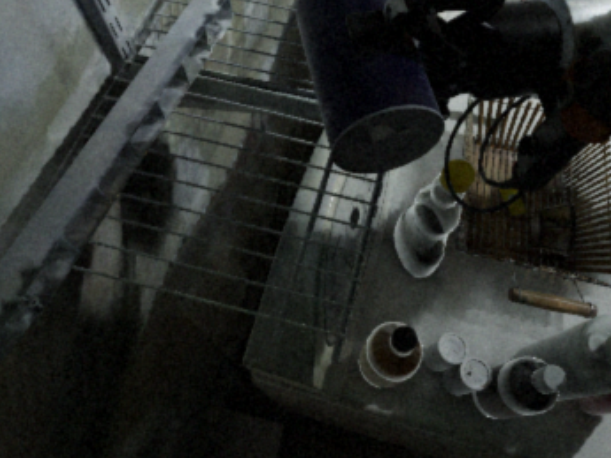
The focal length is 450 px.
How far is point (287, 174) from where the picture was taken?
5.442 ft

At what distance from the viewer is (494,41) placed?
325 mm

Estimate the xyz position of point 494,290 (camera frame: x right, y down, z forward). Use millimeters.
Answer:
(308, 99, 698)

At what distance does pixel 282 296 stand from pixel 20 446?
1.087 ft

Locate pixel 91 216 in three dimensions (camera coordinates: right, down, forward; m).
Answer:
(-0.189, -0.012, 0.420)

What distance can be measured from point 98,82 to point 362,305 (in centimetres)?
45.6

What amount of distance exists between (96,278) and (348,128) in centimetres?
44.1

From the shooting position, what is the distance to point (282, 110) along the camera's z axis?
0.512 m

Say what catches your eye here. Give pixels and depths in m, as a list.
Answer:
- yellow capped clear bottle [427, 241]: 0.611 m
- dark purple canister [383, 124]: 0.298 m

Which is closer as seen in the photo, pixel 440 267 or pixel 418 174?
pixel 440 267

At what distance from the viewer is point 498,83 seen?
33.6cm

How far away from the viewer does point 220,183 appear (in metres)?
0.973

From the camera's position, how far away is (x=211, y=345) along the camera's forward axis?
122.9 cm

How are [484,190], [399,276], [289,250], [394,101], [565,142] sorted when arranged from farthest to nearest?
[484,190]
[399,276]
[289,250]
[565,142]
[394,101]

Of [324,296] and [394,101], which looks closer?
[394,101]

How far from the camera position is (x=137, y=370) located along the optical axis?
31.33 inches

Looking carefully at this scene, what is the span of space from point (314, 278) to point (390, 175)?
0.900ft

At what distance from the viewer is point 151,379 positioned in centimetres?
86.9
